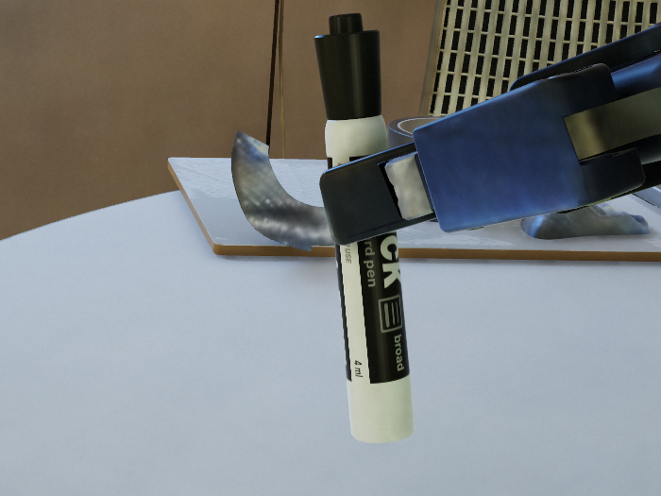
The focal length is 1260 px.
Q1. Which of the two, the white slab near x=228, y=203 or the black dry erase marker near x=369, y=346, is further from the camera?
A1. The white slab.

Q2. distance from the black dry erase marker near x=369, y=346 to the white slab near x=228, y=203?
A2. 40.5 cm.

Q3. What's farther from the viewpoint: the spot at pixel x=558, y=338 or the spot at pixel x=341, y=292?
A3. The spot at pixel x=558, y=338.

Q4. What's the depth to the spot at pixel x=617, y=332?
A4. 59.8 cm.

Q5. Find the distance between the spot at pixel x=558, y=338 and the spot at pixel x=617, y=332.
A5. 3.4 cm.

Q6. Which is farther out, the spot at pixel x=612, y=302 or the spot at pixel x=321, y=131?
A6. The spot at pixel x=321, y=131.

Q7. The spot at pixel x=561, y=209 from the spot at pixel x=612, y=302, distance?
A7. 39.5 cm.

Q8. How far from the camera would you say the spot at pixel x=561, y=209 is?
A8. 25.9 cm.

